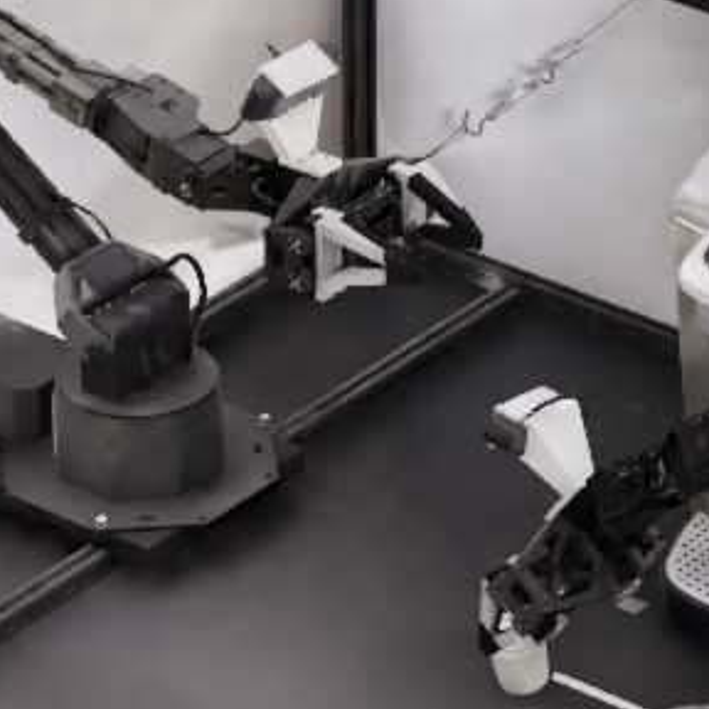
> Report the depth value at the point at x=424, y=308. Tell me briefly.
Depth: 4.80 metres.
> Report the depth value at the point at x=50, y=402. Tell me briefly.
Depth: 4.55 metres.
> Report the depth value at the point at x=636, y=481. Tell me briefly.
Depth: 4.16 metres.
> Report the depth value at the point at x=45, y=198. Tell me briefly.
Depth: 4.49 metres.
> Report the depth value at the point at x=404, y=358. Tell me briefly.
Depth: 4.69 metres.
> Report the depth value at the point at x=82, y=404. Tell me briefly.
Depth: 4.46 metres.
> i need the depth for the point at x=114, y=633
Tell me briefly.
4.39 metres or so.
